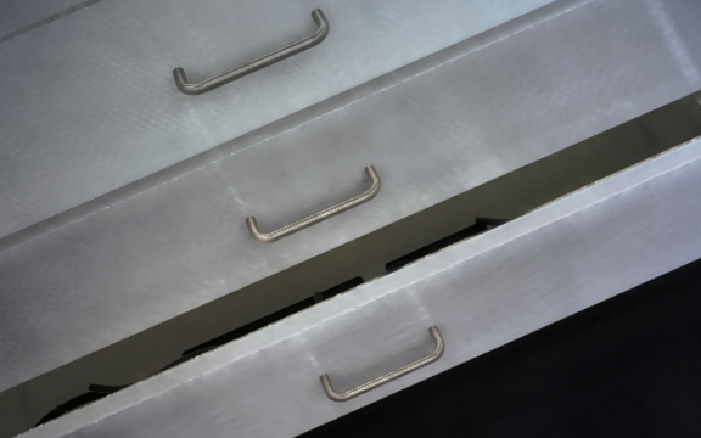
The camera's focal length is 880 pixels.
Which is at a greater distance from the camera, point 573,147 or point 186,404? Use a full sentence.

Of point 573,147 and point 186,404, the one with the larger depth is point 573,147.

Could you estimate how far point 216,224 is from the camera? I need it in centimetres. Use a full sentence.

Seen from the camera, point 216,224 lies at a depth of 68.1 centimetres.

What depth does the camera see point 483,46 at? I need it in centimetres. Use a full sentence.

In this image, the depth of point 483,46 is roughly 64.9 centimetres.

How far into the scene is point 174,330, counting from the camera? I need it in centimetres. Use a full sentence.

From the look of it, point 174,330 is 88.1 centimetres from the camera.

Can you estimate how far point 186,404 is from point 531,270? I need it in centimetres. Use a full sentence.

The distance separating point 531,270 and point 186,404 is roughly 30.6 centimetres.

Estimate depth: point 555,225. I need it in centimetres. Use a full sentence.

Along the camera's viewing axis, point 555,225 is 71.4 centimetres out.

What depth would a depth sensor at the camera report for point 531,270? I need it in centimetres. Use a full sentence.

The camera is separated from point 531,270 by 74.4 centimetres.

